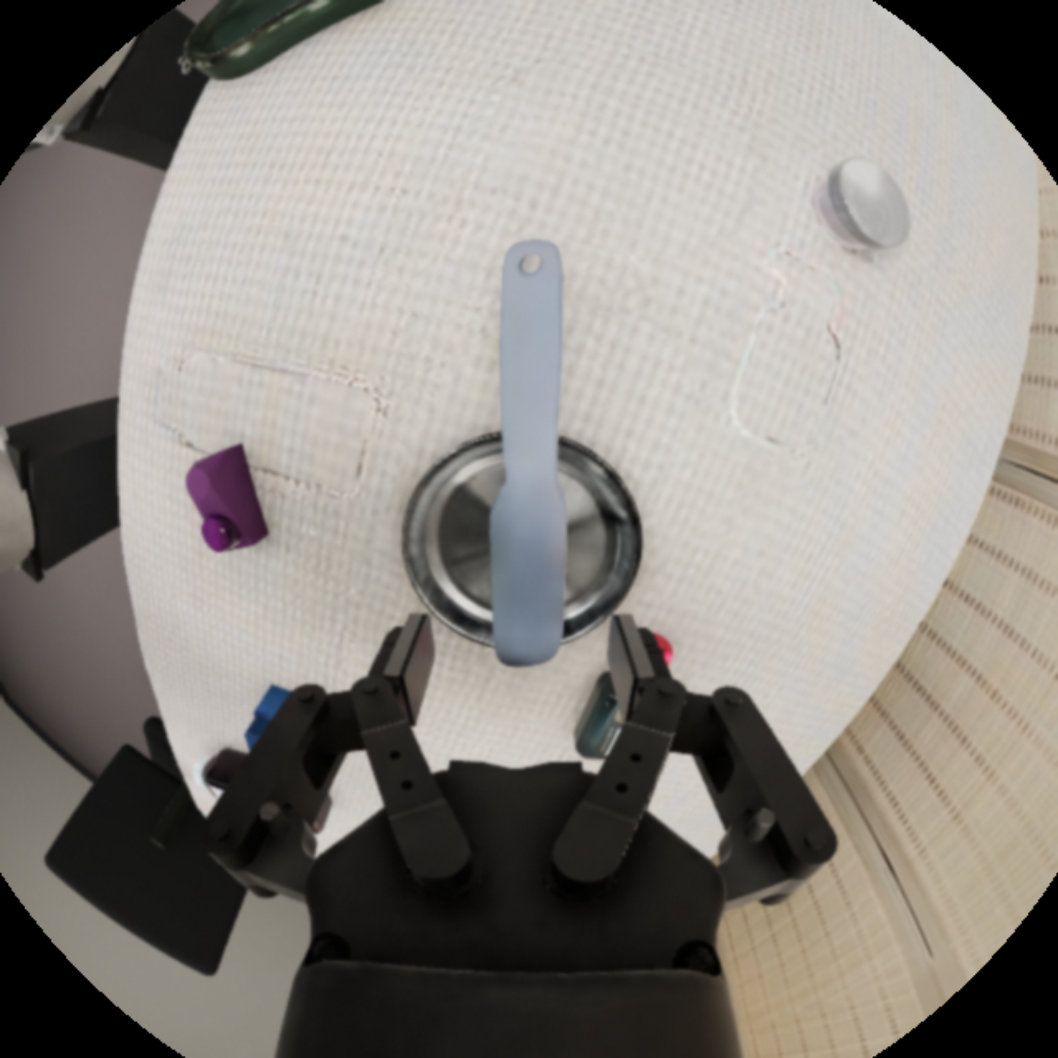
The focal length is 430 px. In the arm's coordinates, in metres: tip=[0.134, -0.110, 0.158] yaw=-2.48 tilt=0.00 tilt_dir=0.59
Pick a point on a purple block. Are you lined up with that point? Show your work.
Purple block: at (233, 488)
Going straight down, the gripper lands at: (523, 559)
Error right in the picture ≈ -0.181 m
Error up in the picture ≈ 0.032 m
Picture right, in the arm's axes = (cos(yaw), sin(yaw)) = (cos(-2.48), sin(-2.48)) = (-0.789, -0.614)
Picture up, in the arm's axes = (-sin(yaw), cos(yaw)) = (0.614, -0.789)
Move = error right · picture right + error up · picture up = -0.181 · (-0.789, -0.614) + 0.032 · (0.614, -0.789) = (0.162, 0.086) m
Target = tip + move = (0.134, -0.110) + (0.162, 0.086) = (0.296, -0.024) m
Length of the move = √(0.162² + 0.086²) = 0.183 m
Lined up (within 0.02 m)? 0.183 ≥ 0.02, so no
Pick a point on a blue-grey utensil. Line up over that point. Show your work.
Blue-grey utensil: at (524, 624)
Going straight down, the gripper lands at: (523, 559)
Error right in the picture ≈ 0.001 m
Error up in the picture ≈ -0.038 m
Picture right, in the arm's axes = (cos(yaw), sin(yaw)) = (cos(-2.48), sin(-2.48)) = (-0.789, -0.614)
Picture up, in the arm's axes = (-sin(yaw), cos(yaw)) = (0.614, -0.789)
Move = error right · picture right + error up · picture up = 0.001 · (-0.789, -0.614) + (-0.038) · (0.614, -0.789) = (-0.024, 0.029) m
Target = tip + move = (0.134, -0.110) + (-0.024, 0.029) = (0.110, -0.081) m
Length of the move = √((-0.024)² + 0.029²) = 0.038 m
Already lined up (within 0.02 m)? 0.038 ≥ 0.02, so no
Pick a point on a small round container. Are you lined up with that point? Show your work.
Small round container: at (819, 192)
Going straight down, the gripper lands at: (523, 559)
Error right in the picture ≈ 0.180 m
Error up in the picture ≈ 0.223 m
Picture right, in the arm's axes = (cos(yaw), sin(yaw)) = (cos(-2.48), sin(-2.48)) = (-0.789, -0.614)
Picture up, in the arm's axes = (-sin(yaw), cos(yaw)) = (0.614, -0.789)
Move = error right · picture right + error up · picture up = 0.180 · (-0.789, -0.614) + 0.223 · (0.614, -0.789) = (-0.005, -0.286) m
Target = tip + move = (0.134, -0.110) + (-0.005, -0.286) = (0.129, -0.396) m
Length of the move = √((-0.005)² + (-0.286)²) = 0.286 m
Lined up (within 0.02 m)? 0.286 ≥ 0.02, so no
